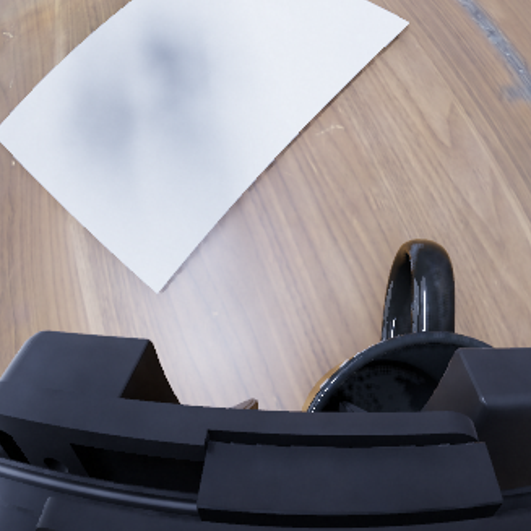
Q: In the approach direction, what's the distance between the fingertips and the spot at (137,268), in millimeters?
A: Looks like 101 millimetres.
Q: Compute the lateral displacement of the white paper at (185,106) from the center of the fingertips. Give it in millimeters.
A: Looks like 82 millimetres left.
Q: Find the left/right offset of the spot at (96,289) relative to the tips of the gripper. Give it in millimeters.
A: Probably 128 millimetres left.
